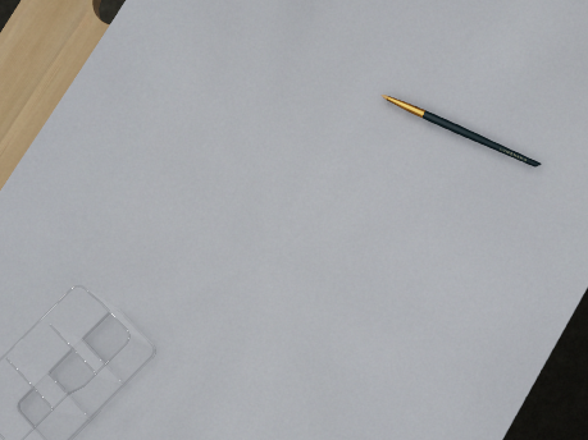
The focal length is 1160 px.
### Please determine how far apart pixel (505, 151) and pixel (566, 255) are. Report lengths in inches. Answer in a sentence.
Pixel (505, 151) and pixel (566, 255) are 4.1 inches apart.

### Where along the depth axis is pixel (566, 255), counting from the camera? Report lengths in inches. Answer in a sentence.
Seen from the camera, pixel (566, 255) lies at a depth of 38.2 inches.

### What's the as-the-crow-flies distance from pixel (413, 331) to pixel (130, 246)? Report lengths in inches. Answer in a sentence.
The real-world distance between pixel (413, 331) and pixel (130, 246) is approximately 10.3 inches.

### At what distance from the camera does pixel (413, 331) appear? Report lengths in inches. Answer in a sentence.
Pixel (413, 331) sits 38.3 inches from the camera.

